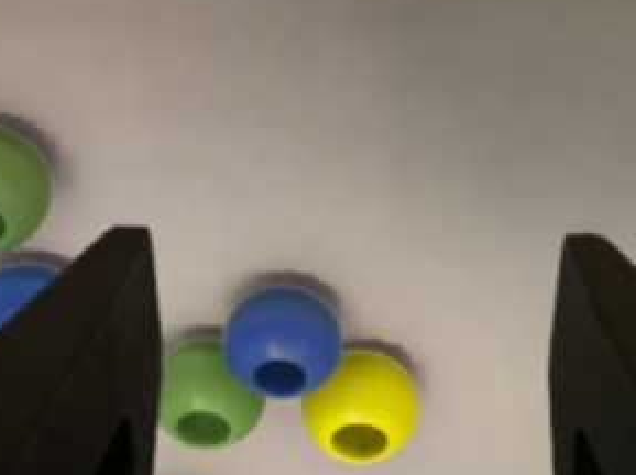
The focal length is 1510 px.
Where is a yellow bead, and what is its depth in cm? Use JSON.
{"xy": [353, 407], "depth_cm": 24.0}
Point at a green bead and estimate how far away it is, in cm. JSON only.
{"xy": [5, 183], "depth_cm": 21.1}
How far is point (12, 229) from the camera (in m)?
0.214
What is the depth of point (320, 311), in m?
0.233
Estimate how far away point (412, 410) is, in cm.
24.4
